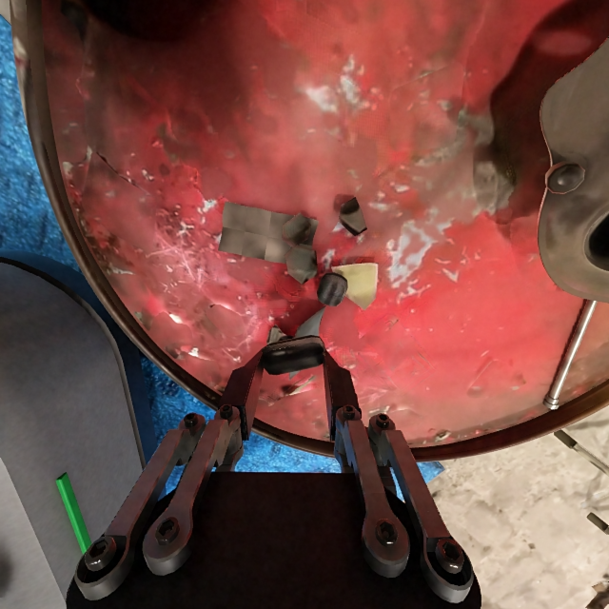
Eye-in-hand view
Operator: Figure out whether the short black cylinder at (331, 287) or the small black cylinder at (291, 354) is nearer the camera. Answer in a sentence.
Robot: The closer one is the small black cylinder.
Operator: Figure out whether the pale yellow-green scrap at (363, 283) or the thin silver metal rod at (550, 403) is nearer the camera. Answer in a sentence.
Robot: The closer one is the pale yellow-green scrap.
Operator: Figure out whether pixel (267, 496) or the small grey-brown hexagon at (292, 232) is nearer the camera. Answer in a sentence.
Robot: The closer one is pixel (267, 496).
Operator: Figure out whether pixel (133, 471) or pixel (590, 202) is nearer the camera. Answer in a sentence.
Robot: The closer one is pixel (590, 202).
